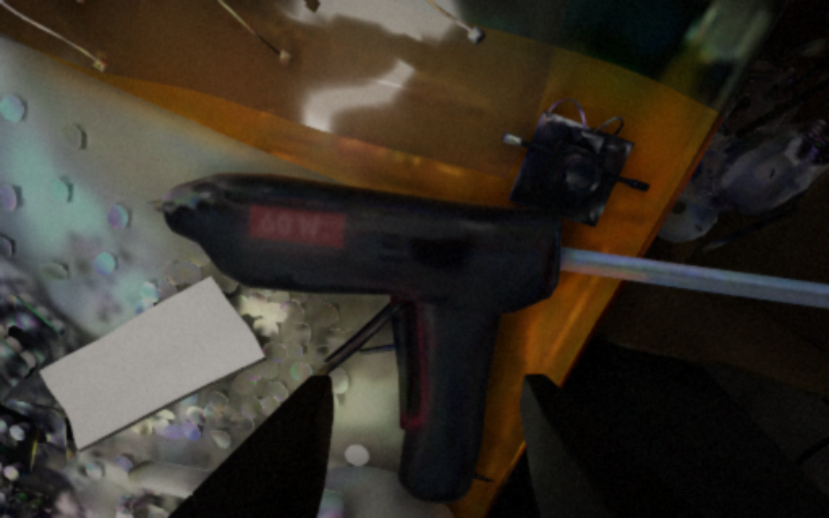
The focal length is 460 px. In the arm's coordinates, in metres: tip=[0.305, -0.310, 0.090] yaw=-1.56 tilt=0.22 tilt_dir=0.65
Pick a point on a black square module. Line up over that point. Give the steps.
Black square module: pixel (577, 154)
Spot straight below the gripper: (451, 266)
Gap right in the image ≈ 0.049 m
Gap up in the image ≈ 0.044 m
Image right, in the arm's axes = (cos(yaw), sin(yaw)) = (cos(-1.56), sin(-1.56)) = (0.011, -1.000)
Image up, in the arm's axes = (-sin(yaw), cos(yaw)) = (1.000, 0.011)
Move = gap right × image right + gap up × image up = 0.049 × (0.011, -1.000) + 0.044 × (1.000, 0.011) = (0.045, -0.049) m
New position = tip + move = (0.305, -0.310) + (0.045, -0.049) = (0.350, -0.359) m
Distance to move = √(0.045² + (-0.049)²) = 0.067 m
Lined up already (within 0.02 m)? 0.067 ≥ 0.02, so no
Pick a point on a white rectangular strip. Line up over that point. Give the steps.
White rectangular strip: pixel (198, 340)
Spot straight below the gripper: (451, 266)
Gap right in the image ≈ -0.137 m
Gap up in the image ≈ -0.057 m
Image right, in the arm's axes = (cos(yaw), sin(yaw)) = (cos(-1.56), sin(-1.56)) = (0.011, -1.000)
Image up, in the arm's axes = (-sin(yaw), cos(yaw)) = (1.000, 0.011)
Move = gap right × image right + gap up × image up = -0.137 × (0.011, -1.000) + (-0.057) × (1.000, 0.011) = (-0.059, 0.136) m
New position = tip + move = (0.305, -0.310) + (-0.059, 0.136) = (0.246, -0.174) m
Distance to move = √((-0.059)² + 0.136²) = 0.148 m
Lined up already (within 0.02 m)? 0.148 ≥ 0.02, so no
